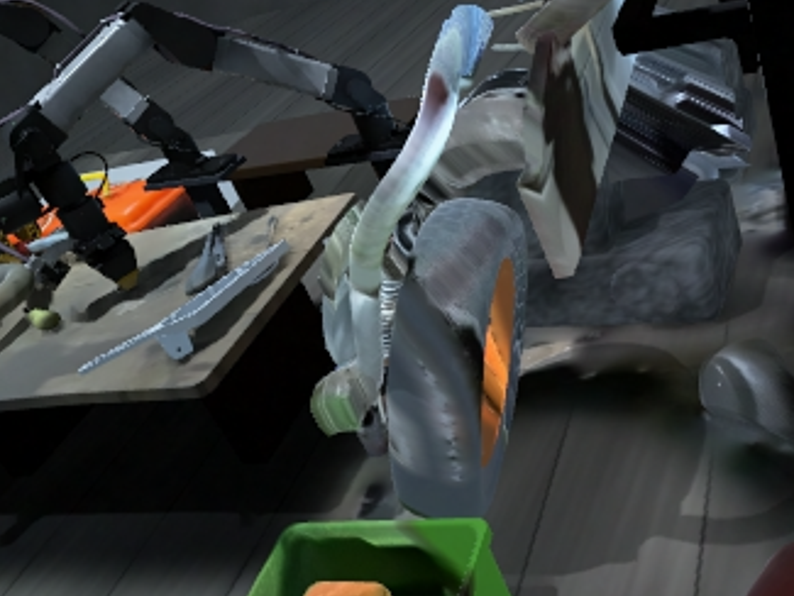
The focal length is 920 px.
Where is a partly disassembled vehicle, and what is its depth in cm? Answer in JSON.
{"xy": [409, 318], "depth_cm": 89.9}
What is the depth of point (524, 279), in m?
1.185
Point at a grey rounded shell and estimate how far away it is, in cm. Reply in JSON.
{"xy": [743, 382], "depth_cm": 109.5}
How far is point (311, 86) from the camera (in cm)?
144.2
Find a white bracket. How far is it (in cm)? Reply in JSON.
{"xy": [179, 323], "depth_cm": 112.8}
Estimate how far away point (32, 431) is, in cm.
152.4
